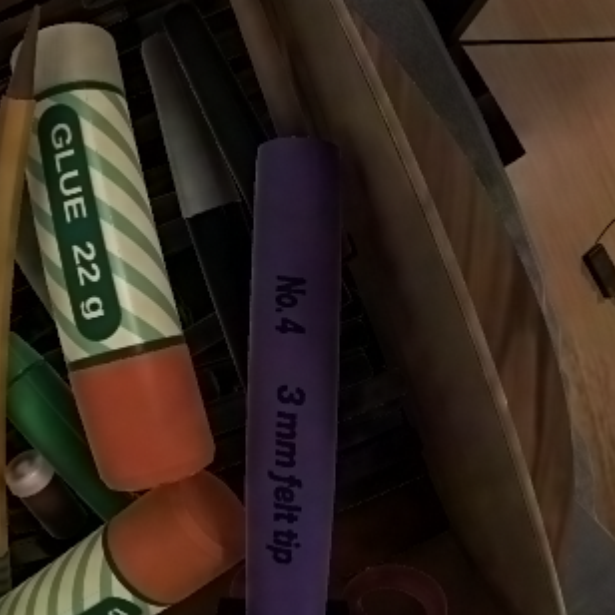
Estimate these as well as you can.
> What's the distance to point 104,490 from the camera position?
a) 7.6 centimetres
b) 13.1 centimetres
b)
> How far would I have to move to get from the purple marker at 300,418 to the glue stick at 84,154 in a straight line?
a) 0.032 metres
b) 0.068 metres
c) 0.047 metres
b)
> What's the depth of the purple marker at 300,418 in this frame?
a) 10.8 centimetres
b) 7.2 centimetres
a)
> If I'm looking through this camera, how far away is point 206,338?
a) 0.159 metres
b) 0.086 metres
a)
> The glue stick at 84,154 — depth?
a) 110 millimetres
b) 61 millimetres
a)
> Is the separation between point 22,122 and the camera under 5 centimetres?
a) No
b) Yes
a)
